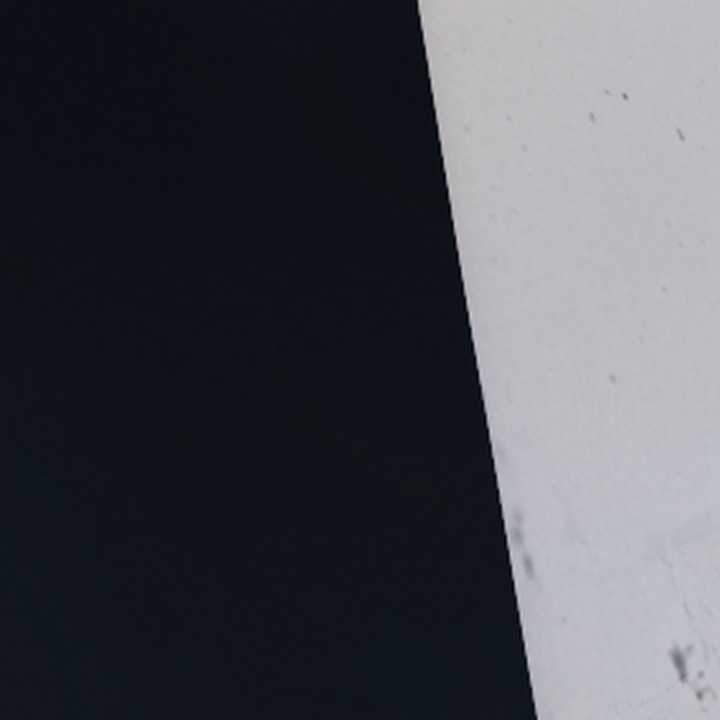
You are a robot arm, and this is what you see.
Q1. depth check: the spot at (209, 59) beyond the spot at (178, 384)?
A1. Yes.

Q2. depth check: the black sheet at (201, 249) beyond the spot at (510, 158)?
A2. No.

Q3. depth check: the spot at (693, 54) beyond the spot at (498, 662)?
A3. Yes.

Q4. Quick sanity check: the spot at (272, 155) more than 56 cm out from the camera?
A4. No.

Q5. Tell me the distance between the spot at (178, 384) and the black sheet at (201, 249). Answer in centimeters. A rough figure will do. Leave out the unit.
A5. 3

